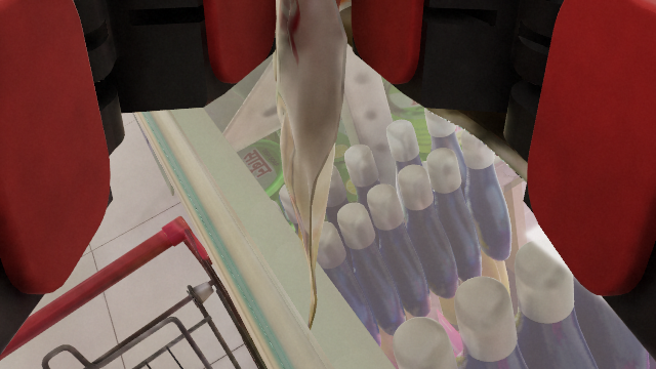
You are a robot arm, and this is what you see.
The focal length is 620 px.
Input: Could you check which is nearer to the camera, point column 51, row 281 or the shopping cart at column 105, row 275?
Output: Point column 51, row 281.
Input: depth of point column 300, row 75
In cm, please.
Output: 14.1 cm.
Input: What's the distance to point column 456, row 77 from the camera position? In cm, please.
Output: 12.1 cm.
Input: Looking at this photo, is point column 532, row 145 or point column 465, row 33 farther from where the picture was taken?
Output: Point column 465, row 33.
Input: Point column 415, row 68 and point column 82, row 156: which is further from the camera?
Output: Point column 415, row 68.
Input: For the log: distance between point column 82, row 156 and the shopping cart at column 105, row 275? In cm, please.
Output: 79.1 cm.
